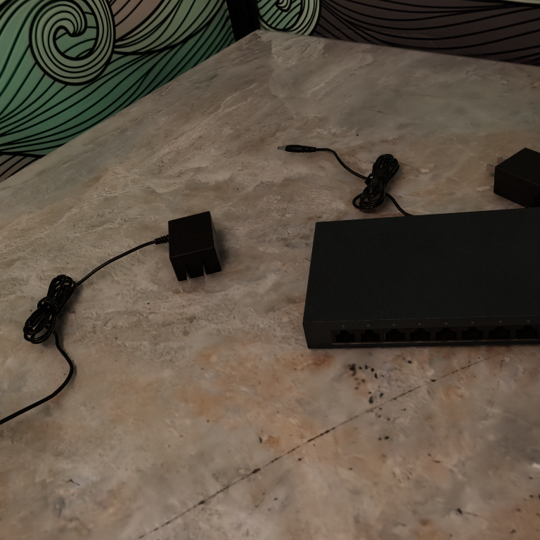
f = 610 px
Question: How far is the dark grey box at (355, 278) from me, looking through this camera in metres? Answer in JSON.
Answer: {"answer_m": 0.390}

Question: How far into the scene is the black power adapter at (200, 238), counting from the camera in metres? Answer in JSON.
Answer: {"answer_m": 0.457}

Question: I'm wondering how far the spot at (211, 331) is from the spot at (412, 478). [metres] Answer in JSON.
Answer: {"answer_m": 0.168}

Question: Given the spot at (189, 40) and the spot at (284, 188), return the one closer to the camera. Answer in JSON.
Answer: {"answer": "spot at (284, 188)"}

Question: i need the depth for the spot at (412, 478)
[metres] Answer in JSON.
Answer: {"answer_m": 0.311}

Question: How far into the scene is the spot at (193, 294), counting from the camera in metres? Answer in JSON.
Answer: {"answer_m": 0.449}

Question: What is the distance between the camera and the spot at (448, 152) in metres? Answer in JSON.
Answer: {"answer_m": 0.526}

